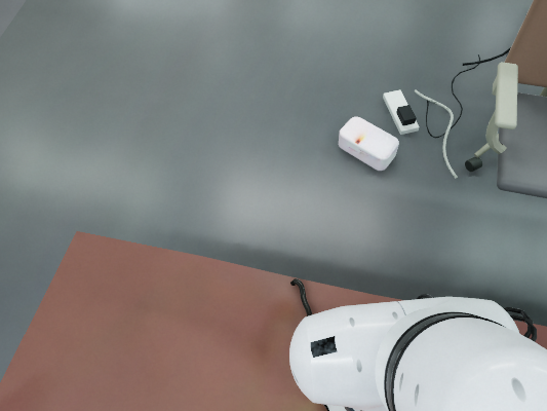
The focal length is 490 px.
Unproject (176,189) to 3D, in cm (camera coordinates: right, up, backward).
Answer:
(-39.2, 6.4, -195.5)

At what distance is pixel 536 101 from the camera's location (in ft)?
4.914

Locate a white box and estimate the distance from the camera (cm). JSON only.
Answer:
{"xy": [385, 148], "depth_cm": 189.1}

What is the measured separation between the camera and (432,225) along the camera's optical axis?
5.947ft

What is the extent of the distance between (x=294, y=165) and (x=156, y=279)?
1.093 meters

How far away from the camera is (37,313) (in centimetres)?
96.3

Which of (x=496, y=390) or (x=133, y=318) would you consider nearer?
(x=496, y=390)

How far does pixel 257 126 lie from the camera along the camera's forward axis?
2.096 meters

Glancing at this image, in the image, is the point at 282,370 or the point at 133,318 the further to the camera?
the point at 133,318

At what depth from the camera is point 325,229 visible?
1.828 m

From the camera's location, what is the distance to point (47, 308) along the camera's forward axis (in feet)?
3.172

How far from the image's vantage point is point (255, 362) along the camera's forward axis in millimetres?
893

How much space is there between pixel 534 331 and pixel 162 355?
62.5cm

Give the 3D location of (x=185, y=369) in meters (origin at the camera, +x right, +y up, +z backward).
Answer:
(-0.162, -0.301, -0.893)

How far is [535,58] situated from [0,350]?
76.94 inches

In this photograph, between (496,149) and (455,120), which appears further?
(455,120)

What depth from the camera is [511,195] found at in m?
1.858

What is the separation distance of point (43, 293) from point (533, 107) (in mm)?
1764
